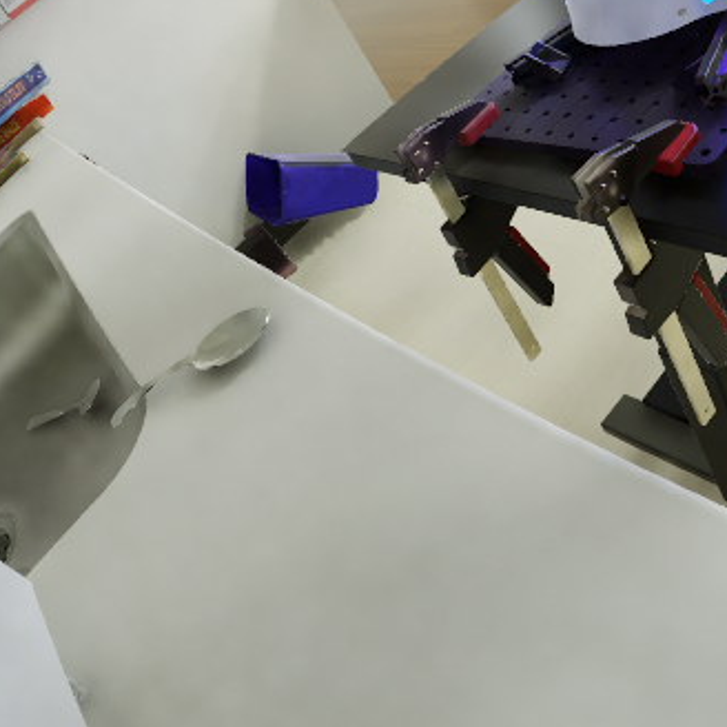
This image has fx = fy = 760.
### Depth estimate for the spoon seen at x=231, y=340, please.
Approximately 39.1 cm.

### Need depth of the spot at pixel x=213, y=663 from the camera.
Approximately 25.7 cm.

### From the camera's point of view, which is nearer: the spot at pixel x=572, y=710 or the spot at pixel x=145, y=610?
The spot at pixel x=572, y=710.

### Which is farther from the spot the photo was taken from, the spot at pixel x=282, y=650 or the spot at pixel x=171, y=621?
The spot at pixel x=171, y=621.

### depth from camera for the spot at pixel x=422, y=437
Approximately 27.4 cm.

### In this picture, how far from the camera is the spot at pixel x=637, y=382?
Approximately 130.0 cm.

